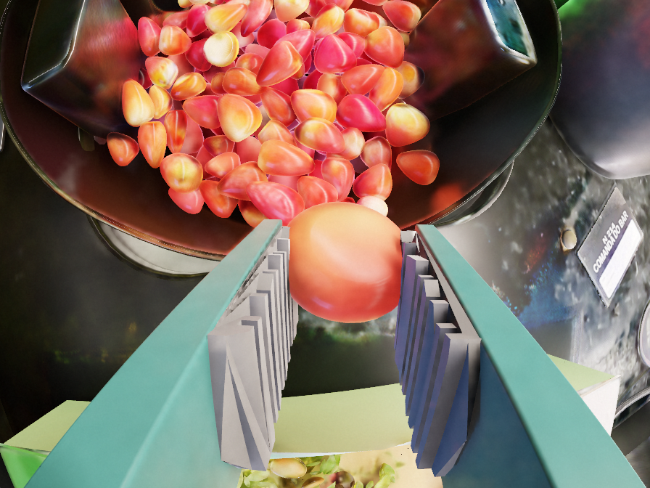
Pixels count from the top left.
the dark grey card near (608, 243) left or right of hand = right
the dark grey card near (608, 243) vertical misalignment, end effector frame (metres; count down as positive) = +0.049
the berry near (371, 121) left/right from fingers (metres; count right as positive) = +0.013
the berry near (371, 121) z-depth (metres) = 0.209
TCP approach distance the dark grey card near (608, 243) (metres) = 0.170
